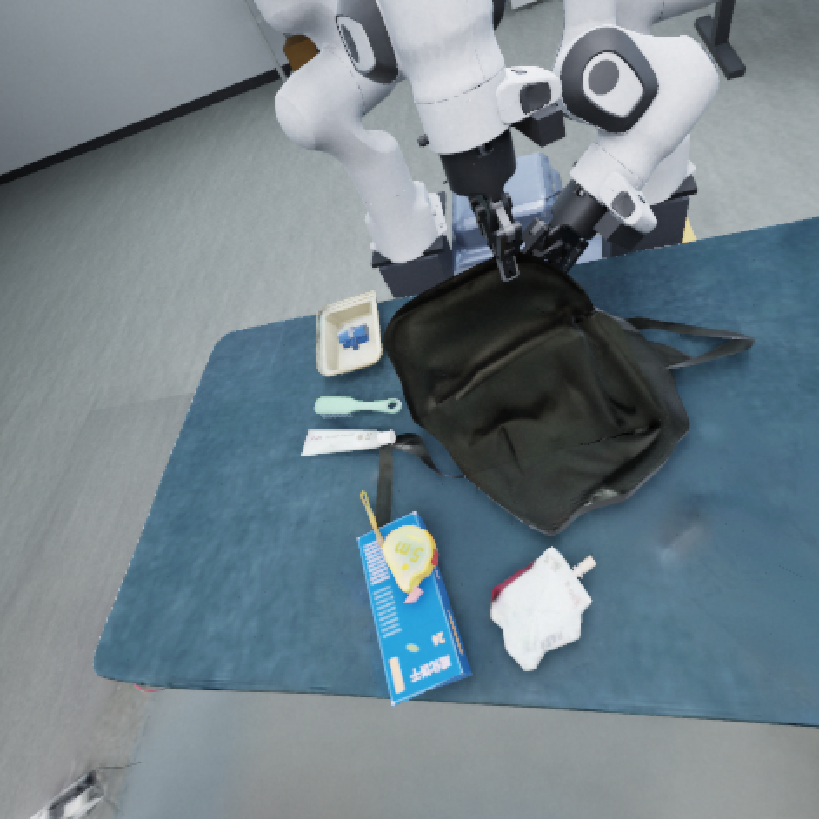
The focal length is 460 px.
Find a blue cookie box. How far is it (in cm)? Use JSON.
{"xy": [426, 659], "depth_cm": 55.8}
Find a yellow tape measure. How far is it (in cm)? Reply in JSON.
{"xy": [419, 550], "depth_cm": 59.6}
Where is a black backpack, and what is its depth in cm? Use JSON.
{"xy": [508, 393], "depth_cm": 69.2}
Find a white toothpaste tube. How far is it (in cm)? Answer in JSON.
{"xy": [329, 444], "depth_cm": 82.1}
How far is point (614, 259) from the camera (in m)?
0.85
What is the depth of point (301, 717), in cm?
131.9
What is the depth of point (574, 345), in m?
0.66
